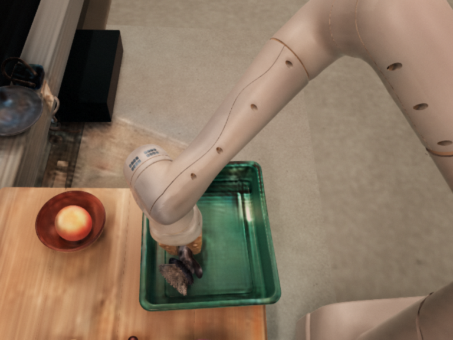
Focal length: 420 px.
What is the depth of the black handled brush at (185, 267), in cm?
82.8
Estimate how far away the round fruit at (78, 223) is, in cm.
85.2
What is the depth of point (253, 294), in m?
0.890
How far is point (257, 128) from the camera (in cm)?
63.7
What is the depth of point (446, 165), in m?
0.585
